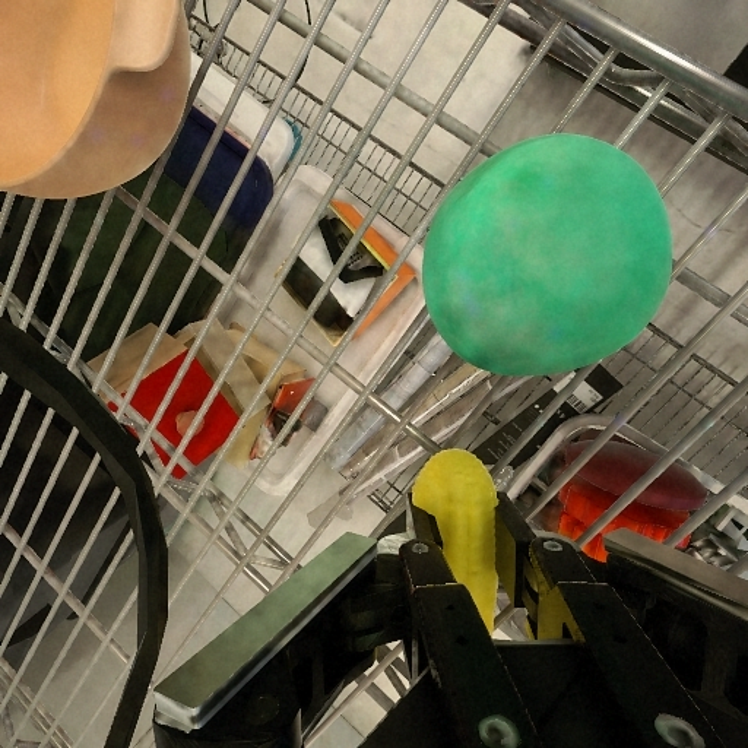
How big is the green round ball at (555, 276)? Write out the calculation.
Real span ≈ 5.9 cm
Edge pixels: (494, 154), (597, 360)
Apparent span = √((597 − 494)² + (360 − 154)²) = 230 px
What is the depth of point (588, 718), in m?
0.072
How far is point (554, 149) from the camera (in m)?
0.104
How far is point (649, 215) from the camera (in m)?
0.101
